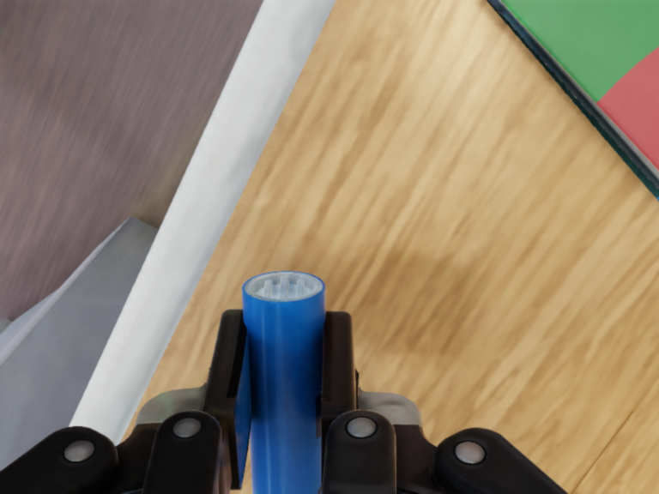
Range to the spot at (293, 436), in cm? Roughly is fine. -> 18cm
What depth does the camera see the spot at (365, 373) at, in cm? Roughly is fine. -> 24cm
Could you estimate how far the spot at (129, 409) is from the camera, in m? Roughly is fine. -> 0.26m
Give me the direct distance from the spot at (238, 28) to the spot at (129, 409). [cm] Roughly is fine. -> 73cm
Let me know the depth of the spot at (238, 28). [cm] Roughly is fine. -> 92cm
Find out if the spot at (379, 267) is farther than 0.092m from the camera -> yes
